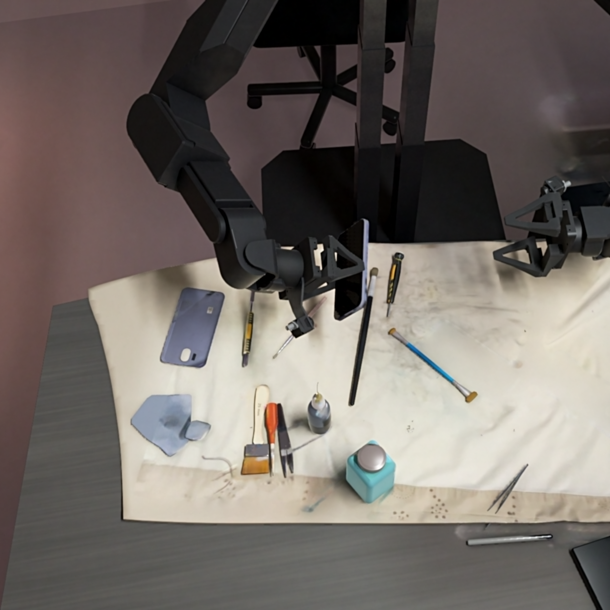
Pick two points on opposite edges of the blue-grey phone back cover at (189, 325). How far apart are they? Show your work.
Physical size ≈ 7.8 cm
Opposite edges: (172, 321), (214, 333)
Size in the image = sqrt((214 - 172)^2 + (333 - 321)^2) = 44 px
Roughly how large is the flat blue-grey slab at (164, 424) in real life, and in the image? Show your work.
Physical size ≈ 8.6 cm
Opposite edges: (145, 438), (191, 407)
Size in the image = sqrt((191 - 145)^2 + (438 - 407)^2) = 55 px
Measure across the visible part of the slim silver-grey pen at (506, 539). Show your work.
Physical size ≈ 12.2 cm
Opposite edges: (467, 542), (552, 536)
Size in the image = sqrt((552 - 467)^2 + (542 - 536)^2) = 85 px
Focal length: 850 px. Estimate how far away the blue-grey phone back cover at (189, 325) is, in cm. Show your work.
Depth = focal length * physical size / size in the image = 850 * 7.8 / 44 = 150.7 cm
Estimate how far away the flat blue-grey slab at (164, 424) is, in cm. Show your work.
Depth = focal length * physical size / size in the image = 850 * 8.6 / 55 = 132.9 cm
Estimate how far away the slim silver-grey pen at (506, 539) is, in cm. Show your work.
Depth = focal length * physical size / size in the image = 850 * 12.2 / 85 = 122.0 cm
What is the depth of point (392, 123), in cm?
261.7
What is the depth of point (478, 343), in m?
1.392
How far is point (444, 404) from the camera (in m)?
1.335
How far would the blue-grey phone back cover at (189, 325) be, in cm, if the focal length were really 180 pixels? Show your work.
Depth = focal length * physical size / size in the image = 180 * 7.8 / 44 = 31.9 cm
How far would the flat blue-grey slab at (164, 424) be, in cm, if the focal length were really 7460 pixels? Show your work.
Depth = focal length * physical size / size in the image = 7460 * 8.6 / 55 = 1166.5 cm
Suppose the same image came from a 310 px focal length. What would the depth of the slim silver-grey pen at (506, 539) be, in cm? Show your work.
Depth = focal length * physical size / size in the image = 310 * 12.2 / 85 = 44.5 cm
